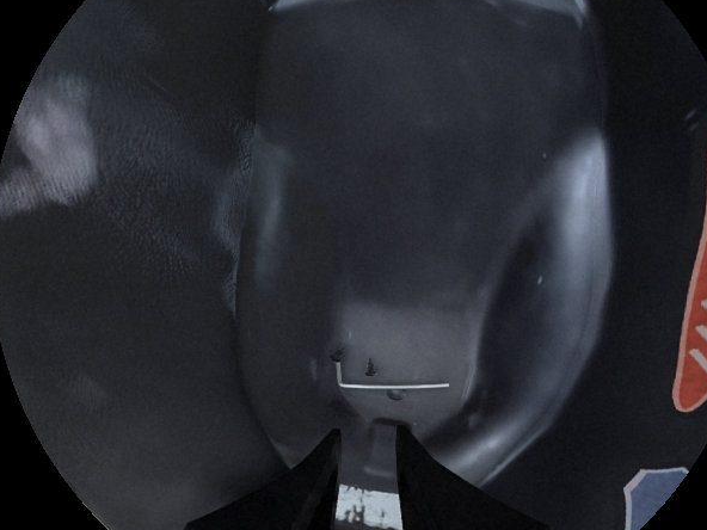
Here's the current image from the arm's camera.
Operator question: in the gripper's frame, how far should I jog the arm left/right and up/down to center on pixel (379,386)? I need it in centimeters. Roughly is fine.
It's 1 centimeter right and 7 centimeters down in the gripper's frame.
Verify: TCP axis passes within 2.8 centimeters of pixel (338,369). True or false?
False
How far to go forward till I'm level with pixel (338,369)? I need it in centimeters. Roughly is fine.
Estimated 16 centimeters.
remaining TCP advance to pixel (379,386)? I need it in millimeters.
147 millimeters or so.
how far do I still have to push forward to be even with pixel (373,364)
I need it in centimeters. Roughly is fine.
Pixel (373,364) is 15 centimeters ahead.
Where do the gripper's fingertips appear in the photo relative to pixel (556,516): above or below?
In the photo, the gripper's fingertips are above pixel (556,516).
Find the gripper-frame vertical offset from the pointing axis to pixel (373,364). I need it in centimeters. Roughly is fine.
The gripper should go 5 centimeters down.
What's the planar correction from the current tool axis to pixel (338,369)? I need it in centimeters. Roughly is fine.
The sideways and vertical offset from the gripper's axis to pixel (338,369) is 3 centimeters left and 6 centimeters down.
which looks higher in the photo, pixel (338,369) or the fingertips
In the photo, pixel (338,369) appears higher than the fingertips.
